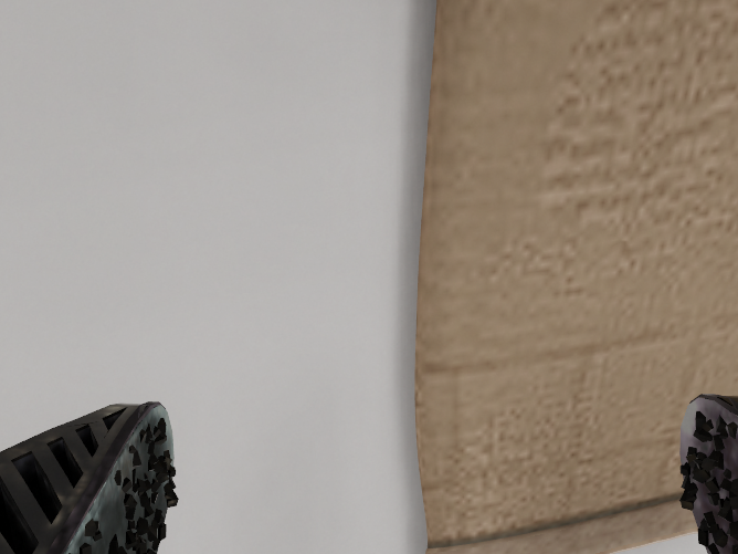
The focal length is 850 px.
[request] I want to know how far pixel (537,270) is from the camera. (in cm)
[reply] That's 17.4 cm.
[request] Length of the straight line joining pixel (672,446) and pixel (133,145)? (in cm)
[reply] That's roughly 15.0 cm.
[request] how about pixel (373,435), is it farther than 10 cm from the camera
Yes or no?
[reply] Yes.
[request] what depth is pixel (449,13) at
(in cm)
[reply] About 14.2 cm.
